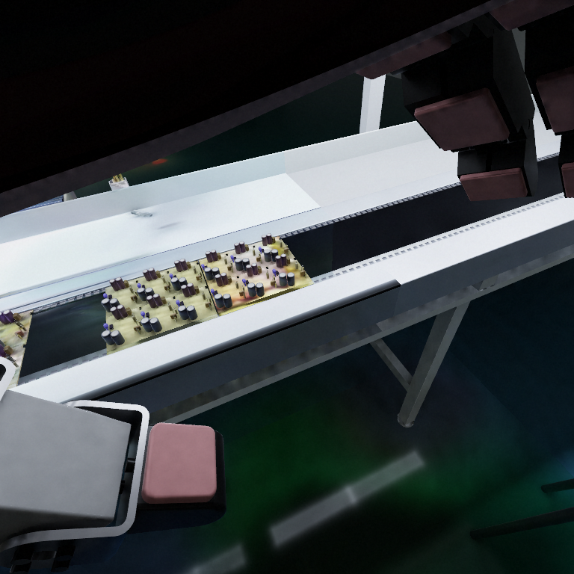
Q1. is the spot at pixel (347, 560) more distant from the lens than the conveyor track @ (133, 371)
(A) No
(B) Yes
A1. B

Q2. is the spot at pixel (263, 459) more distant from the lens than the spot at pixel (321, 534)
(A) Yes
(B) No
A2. A

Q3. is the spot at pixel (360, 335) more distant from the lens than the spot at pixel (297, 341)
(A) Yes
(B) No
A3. A

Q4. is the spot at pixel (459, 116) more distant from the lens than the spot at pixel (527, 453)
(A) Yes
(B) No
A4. B

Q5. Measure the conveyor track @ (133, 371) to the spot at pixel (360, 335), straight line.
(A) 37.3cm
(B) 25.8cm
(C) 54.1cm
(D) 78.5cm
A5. A

